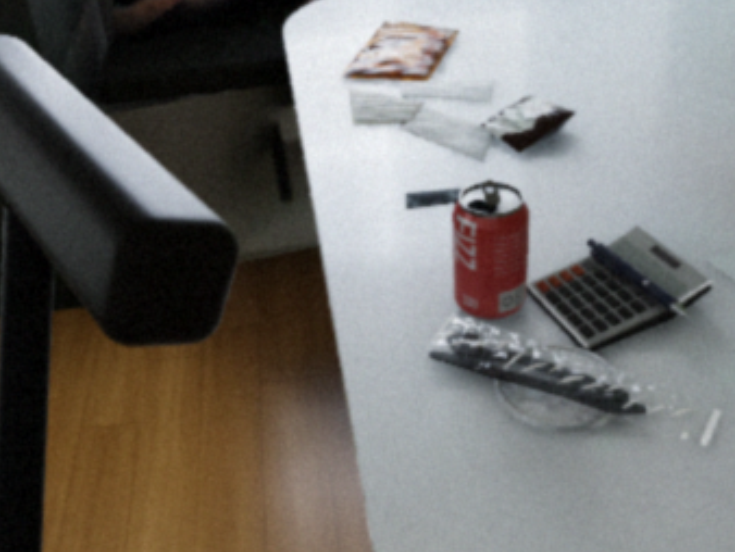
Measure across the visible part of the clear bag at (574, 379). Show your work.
Physical size ≈ 23.5 cm
Opposite edges: (437, 333), (715, 427)
Size in the image = √((715 - 437)² + (427 - 333)²) = 293 px
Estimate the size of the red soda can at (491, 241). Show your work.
Physical size ≈ 13.1 cm
Opposite edges: (491, 180), (491, 321)
Size in the image = 321 - 180 = 141 px
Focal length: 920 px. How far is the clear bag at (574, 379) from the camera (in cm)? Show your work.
Depth = focal length × physical size / size in the image = 920 × 23.5 / 293 = 73.8 cm
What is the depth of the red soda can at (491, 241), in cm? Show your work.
Depth = focal length × physical size / size in the image = 920 × 13.1 / 141 = 85.5 cm
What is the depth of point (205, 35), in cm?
217.3
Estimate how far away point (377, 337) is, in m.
0.864
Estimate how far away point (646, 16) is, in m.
1.408
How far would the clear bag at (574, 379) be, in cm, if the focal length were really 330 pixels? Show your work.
Depth = focal length × physical size / size in the image = 330 × 23.5 / 293 = 26.5 cm
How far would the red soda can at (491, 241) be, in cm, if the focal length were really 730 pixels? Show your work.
Depth = focal length × physical size / size in the image = 730 × 13.1 / 141 = 67.8 cm
